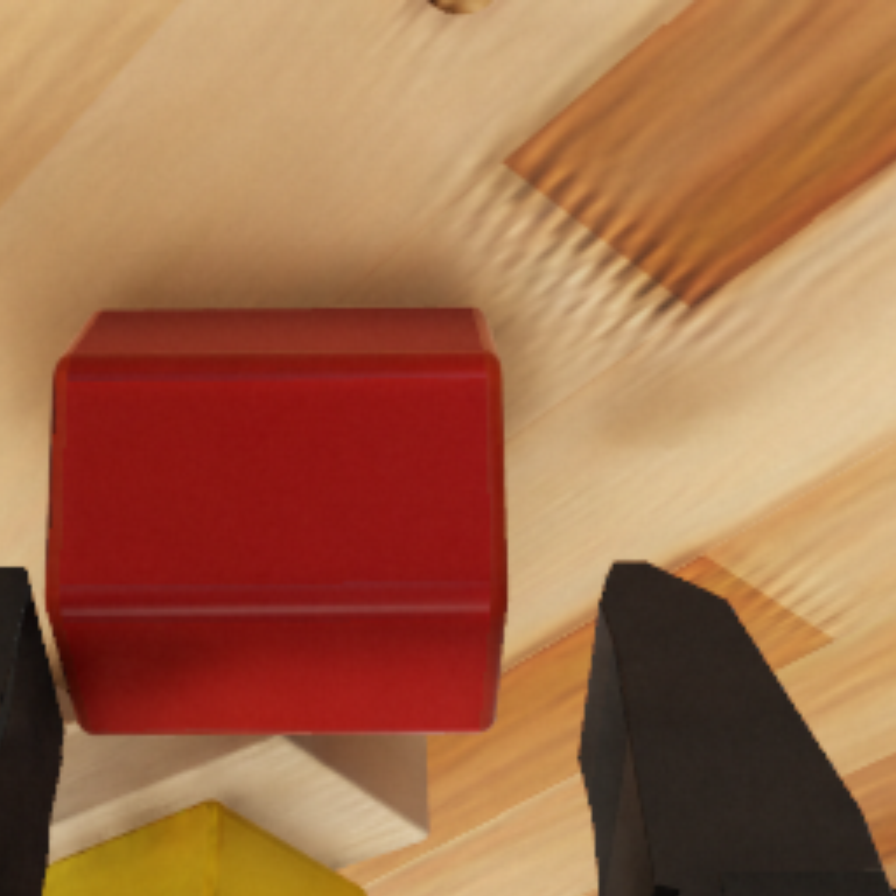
- Please tell me the depth of the red hexagonal prism at [292, 603] as seen from the camera. I need it in cm.
- 13.1 cm
- Looking at the red hexagonal prism at [292, 603], how wide is it (cm)?
- 4.0 cm
